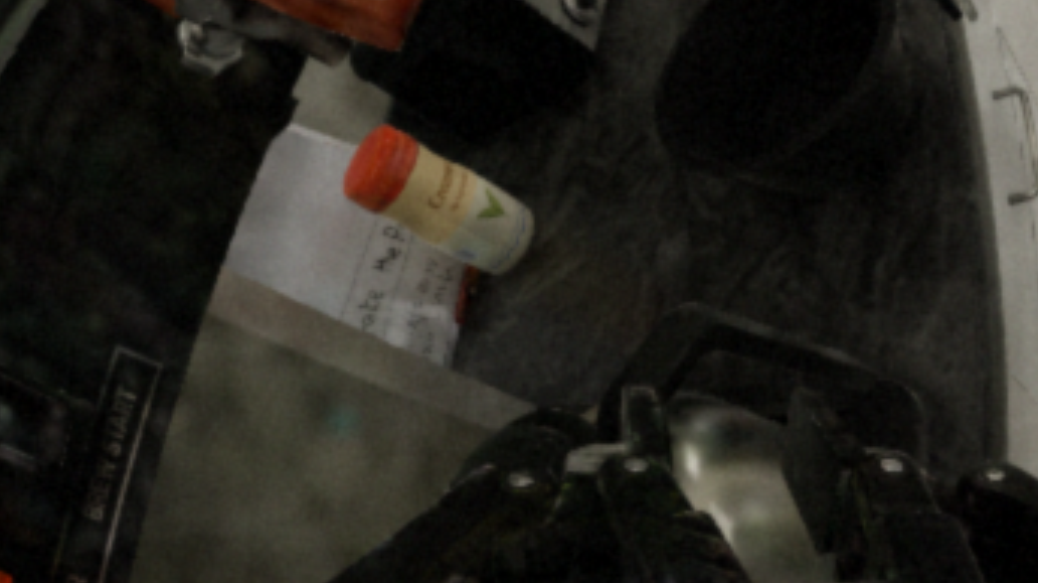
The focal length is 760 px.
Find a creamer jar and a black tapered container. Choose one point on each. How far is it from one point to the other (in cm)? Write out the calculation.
Creamer jar: pixel (433, 191), depth ≈ 64.0 cm
Black tapered container: pixel (831, 67), depth ≈ 50.6 cm
Gap across the image ≈ 31.3 cm
Depth gap = 64.0 − 50.6 = 13.4 cm
Total distance = √(gap across the image² + depth gap²) = √(31.3² + 13.4²) = 34.0 cm
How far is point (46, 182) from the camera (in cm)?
13.0
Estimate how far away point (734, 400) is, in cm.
40.8
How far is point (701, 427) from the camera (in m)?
0.32
